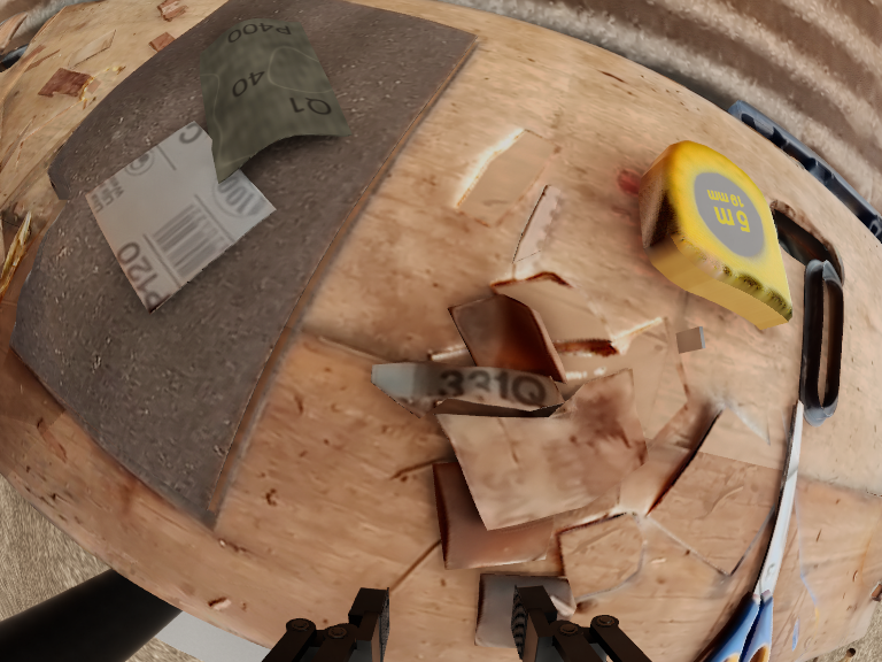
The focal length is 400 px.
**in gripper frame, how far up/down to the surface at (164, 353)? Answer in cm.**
The up/down offset of the surface at (164, 353) from the tool axis, in gripper coordinates, is 7.9 centimetres up.

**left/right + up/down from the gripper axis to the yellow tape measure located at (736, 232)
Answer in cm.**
To center the yellow tape measure located at (736, 232) on the tool axis, the gripper moves 12.4 centimetres to the right and 13.0 centimetres up.

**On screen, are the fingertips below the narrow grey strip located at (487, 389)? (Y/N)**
Y.

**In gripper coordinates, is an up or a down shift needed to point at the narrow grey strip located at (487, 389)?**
In the tool frame, the vertical direction toward the narrow grey strip located at (487, 389) is up.

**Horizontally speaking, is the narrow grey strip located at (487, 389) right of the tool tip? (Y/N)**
Y

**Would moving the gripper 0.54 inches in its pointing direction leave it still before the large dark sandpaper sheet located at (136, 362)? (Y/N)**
Y

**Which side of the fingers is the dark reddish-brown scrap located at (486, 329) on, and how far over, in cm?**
For the dark reddish-brown scrap located at (486, 329): 1.4 centimetres to the right.

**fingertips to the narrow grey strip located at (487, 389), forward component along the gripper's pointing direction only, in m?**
0.035 metres or so.

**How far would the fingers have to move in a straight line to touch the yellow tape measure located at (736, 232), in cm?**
Looks like 18.1 centimetres.

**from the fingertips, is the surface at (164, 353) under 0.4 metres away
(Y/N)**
Y

